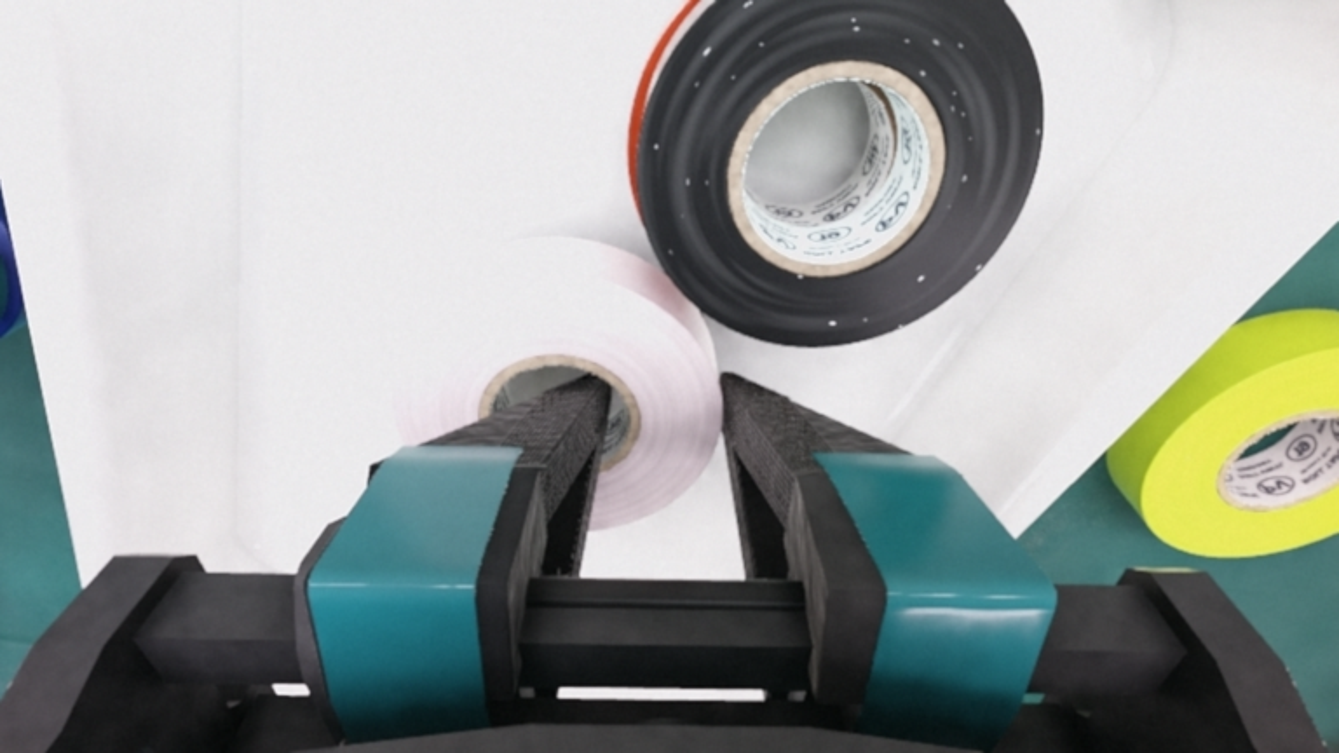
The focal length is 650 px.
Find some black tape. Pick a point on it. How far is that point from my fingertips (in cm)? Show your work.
Where the fingertips would meet: pixel (665, 386), depth ~ 16.2 cm
Black tape: pixel (978, 128), depth ~ 10.8 cm
Ahead = object depth - fingertip depth = 10.8 - 16.2 = -5.4 cm
Right of the fingertips ~ 5.3 cm
Down from the fingertips ~ -4.4 cm
Distance = sqrt(ahead**2 + right**2 + down**2) = sqrt((-5.4)**2 + 5.3**2 + (-4.4)**2) = 8.8 cm
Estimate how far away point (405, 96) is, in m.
0.143
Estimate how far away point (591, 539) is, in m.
0.223
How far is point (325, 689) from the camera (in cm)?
7.8
